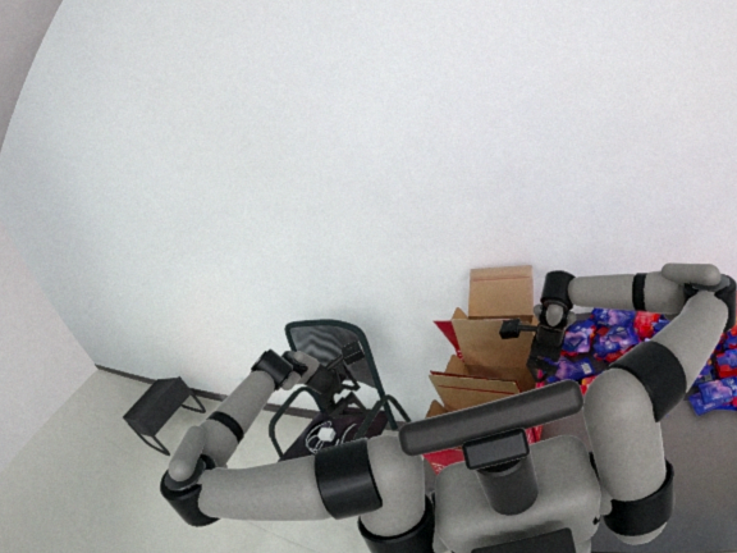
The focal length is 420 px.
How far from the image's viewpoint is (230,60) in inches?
50.24

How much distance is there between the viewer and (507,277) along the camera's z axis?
1264mm

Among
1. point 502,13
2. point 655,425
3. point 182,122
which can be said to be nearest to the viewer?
point 655,425

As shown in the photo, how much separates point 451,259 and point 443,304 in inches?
8.07

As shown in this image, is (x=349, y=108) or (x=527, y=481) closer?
(x=527, y=481)

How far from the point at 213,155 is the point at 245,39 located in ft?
1.744

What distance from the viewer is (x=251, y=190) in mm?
1598

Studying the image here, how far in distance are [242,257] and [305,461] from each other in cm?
156.1

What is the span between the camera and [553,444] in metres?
0.435

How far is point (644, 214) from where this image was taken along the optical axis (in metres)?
0.982

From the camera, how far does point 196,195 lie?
177.0 cm

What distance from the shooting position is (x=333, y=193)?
143.4cm

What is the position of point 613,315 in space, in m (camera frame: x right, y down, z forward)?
(0.744, 0.118, 1.111)

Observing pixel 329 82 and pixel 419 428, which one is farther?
pixel 329 82

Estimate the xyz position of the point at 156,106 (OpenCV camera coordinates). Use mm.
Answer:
(-929, -742, 1558)

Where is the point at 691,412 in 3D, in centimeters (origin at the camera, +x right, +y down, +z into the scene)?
(78.8, 33.3, 76.3)

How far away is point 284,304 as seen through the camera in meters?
1.936

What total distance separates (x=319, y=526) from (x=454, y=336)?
1.330 meters

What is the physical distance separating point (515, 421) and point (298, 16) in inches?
48.57

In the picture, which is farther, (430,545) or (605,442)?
(430,545)

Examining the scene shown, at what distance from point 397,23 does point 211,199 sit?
3.703 ft

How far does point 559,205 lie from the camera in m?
1.095

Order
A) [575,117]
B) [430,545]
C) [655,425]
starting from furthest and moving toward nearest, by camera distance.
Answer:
[575,117] > [430,545] > [655,425]
